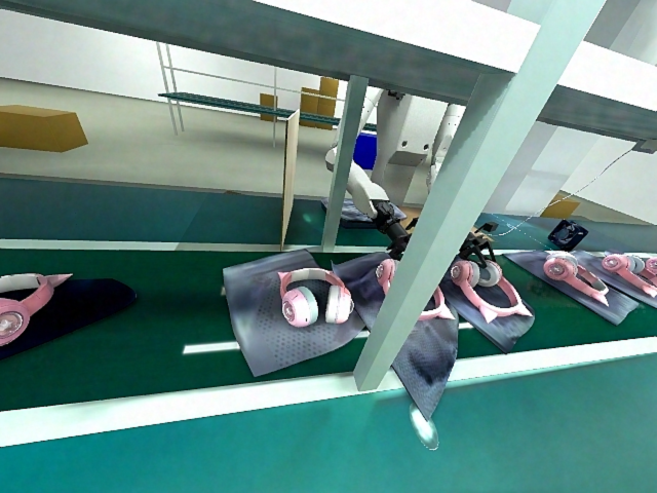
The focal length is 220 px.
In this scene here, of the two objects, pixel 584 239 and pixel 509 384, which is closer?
pixel 509 384

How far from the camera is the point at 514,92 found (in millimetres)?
167

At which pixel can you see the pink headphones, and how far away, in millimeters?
[304, 300], 489 millimeters

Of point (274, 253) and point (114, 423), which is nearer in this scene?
point (114, 423)

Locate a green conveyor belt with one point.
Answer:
(199, 345)

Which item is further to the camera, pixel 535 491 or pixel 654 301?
pixel 654 301

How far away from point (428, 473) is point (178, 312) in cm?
57.1

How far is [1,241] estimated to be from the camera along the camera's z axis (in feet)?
1.989

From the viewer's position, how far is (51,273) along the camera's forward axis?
1.805 feet

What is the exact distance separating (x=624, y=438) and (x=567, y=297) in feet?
1.644

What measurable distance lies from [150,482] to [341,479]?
0.264 m

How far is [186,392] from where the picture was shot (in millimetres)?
391

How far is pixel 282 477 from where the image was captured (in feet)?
1.070

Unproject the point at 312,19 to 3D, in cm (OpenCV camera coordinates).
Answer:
(-0.9, -13.0, 12.8)

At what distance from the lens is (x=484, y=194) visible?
21.7 centimetres

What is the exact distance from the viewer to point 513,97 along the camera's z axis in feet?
0.554

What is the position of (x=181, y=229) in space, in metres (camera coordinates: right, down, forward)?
(-0.515, -0.059, 0.781)

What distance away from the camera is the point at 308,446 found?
14.13 inches

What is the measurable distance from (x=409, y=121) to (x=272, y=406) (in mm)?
1148
